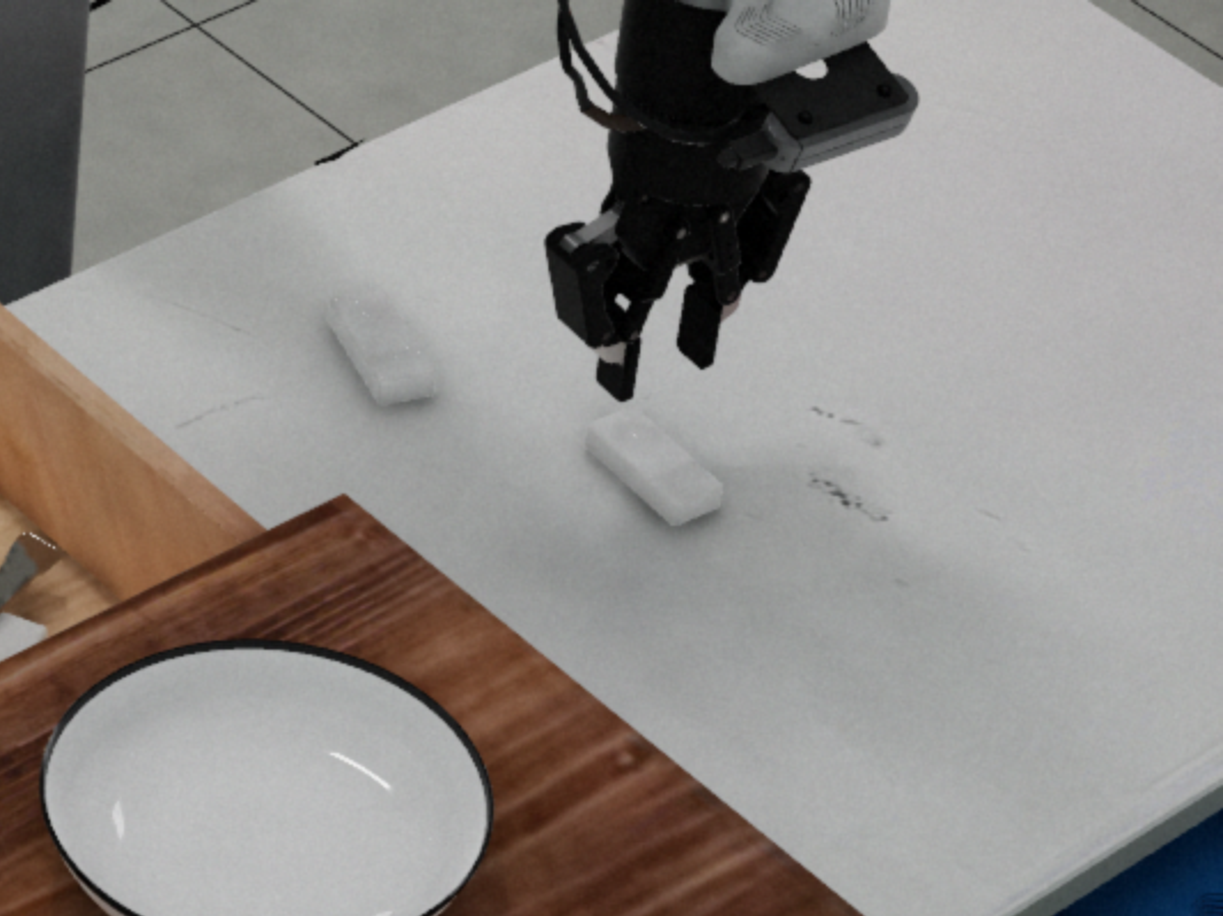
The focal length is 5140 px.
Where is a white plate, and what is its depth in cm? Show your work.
Location: (391, 809)
Edge pixels: (39, 778), (488, 778)
Apparent size = 488 - 39 = 449 px
Actual size ≈ 17.7 cm
Distance from the camera = focal length × actual size / apparent size = 5140 × 17.7 / 449 = 202.6 cm
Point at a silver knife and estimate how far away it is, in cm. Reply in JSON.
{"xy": [14, 577], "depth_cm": 225.9}
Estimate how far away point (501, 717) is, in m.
2.101
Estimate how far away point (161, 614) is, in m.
2.128
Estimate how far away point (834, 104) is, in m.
2.237
